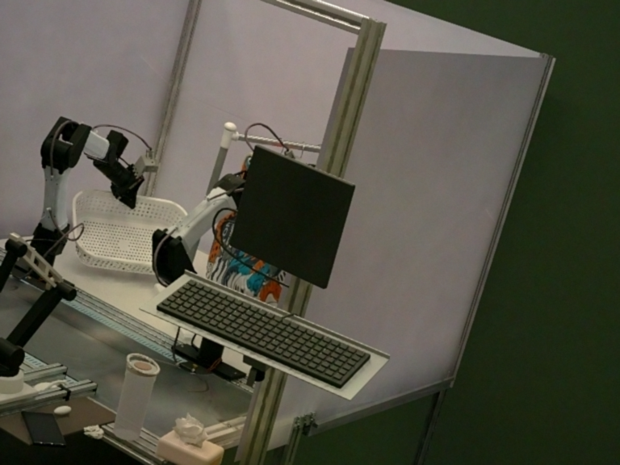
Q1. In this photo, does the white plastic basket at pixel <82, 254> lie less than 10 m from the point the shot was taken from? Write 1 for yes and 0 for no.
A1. 1

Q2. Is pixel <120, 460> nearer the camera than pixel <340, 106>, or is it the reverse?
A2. Pixel <340, 106> is closer.

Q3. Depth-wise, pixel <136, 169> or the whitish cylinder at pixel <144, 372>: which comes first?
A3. Closer: the whitish cylinder at pixel <144, 372>

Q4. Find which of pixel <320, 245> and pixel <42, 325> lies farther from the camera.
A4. Pixel <42, 325> sits farther back.

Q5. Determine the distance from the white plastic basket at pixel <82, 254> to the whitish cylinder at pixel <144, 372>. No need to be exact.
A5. They're about 1.1 m apart.

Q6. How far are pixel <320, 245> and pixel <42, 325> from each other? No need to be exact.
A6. Looks like 1.0 m.

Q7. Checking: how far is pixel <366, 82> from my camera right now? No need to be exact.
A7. Pixel <366, 82> sits about 3.2 m away.

